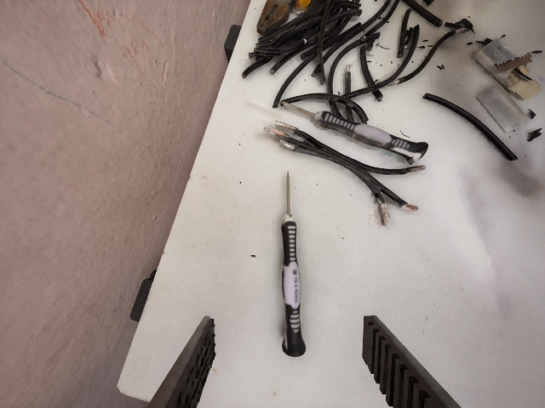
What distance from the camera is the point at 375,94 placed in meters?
0.162

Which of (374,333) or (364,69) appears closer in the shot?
(374,333)

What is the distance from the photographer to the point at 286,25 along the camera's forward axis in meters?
0.169

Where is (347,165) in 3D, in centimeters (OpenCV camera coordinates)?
(6.8, -3.5, 14.4)

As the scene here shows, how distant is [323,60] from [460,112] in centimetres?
14.8

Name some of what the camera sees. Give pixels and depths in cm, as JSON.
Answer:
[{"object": "translucent plastic block", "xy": [498, 110], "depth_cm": 16.0}, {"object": "open cardboard box", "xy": [489, 52], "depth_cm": 16.5}]

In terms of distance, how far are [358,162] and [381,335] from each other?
0.418 ft

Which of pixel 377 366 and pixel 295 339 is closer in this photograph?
pixel 377 366

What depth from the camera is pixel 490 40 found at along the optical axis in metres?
0.174

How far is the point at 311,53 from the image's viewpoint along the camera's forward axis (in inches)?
6.58

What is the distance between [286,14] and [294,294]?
27.6cm

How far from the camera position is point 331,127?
0.495 ft

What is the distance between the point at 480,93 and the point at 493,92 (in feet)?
0.035

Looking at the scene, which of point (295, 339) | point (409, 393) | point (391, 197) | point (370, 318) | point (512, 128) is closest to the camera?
point (409, 393)

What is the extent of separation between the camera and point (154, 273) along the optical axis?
0.176 m

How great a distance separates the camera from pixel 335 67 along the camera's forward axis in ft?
0.547

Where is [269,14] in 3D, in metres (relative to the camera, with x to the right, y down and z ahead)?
(-0.003, -0.202, 0.169)

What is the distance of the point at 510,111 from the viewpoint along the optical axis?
0.158 meters
